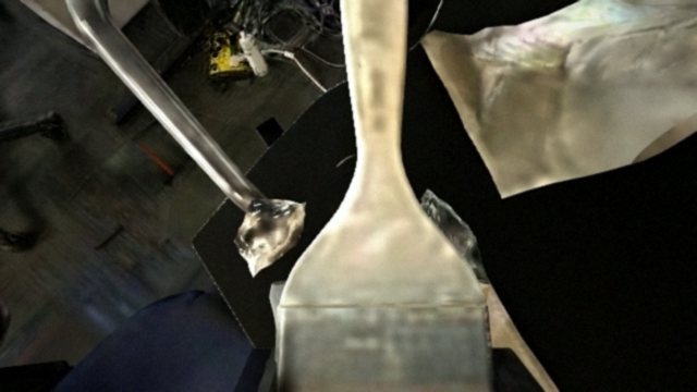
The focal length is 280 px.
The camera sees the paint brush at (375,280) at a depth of 6.5 centimeters.
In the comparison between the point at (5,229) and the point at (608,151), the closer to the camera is the point at (608,151).
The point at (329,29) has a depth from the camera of 104.4 centimeters.
